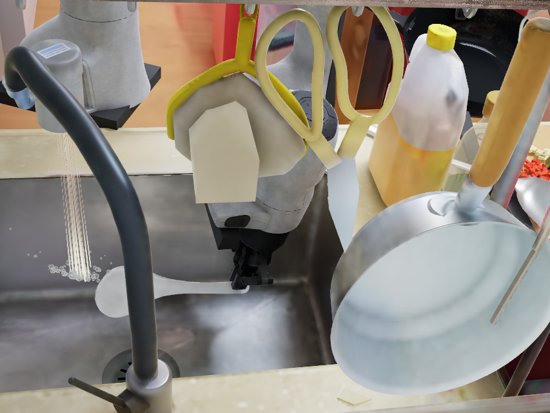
Quick check: how far is the yellow scissors @ (x=343, y=202) from the black faucet @ (x=56, y=63)? -> 14.0 inches
Distance, the spot at (x=380, y=135) to the aluminium saucepan @ (x=422, y=250)? -> 15.8 inches
how far away is the black faucet @ (x=56, y=63) from the camera in this shot -> 29.4 inches
At what distance from the camera does the spot at (x=416, y=111) appear? -> 37.7 inches
Range to the spot at (x=233, y=76)? -> 18.3 inches
